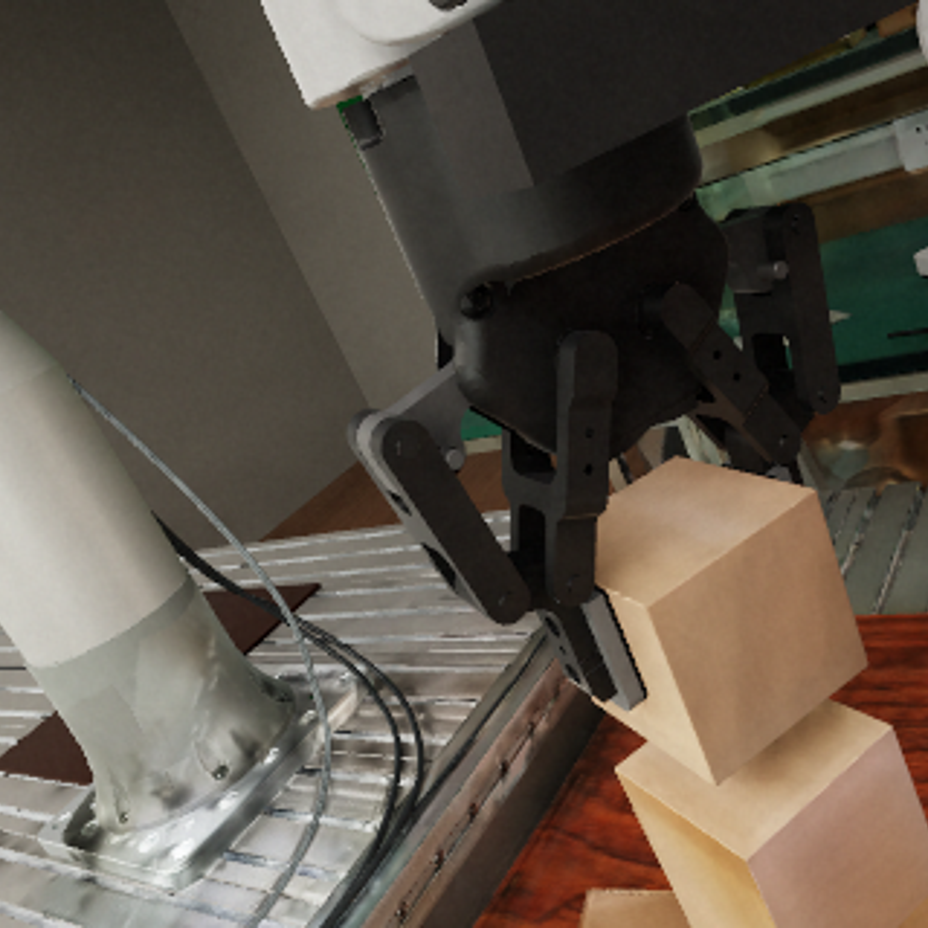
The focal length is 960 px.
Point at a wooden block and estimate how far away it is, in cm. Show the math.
Location: (746, 601)
Opposite edges: (727, 779), (733, 470)
Size in the image = √((733 - 727)² + (779 - 470)²) = 309 px
Real size ≈ 8.4 cm
Distance = focal length · real size / size in the image = 960 · 8.4 / 309 = 26.1 cm
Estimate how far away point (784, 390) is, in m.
0.273
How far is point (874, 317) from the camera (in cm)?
131.7
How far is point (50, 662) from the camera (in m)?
0.679
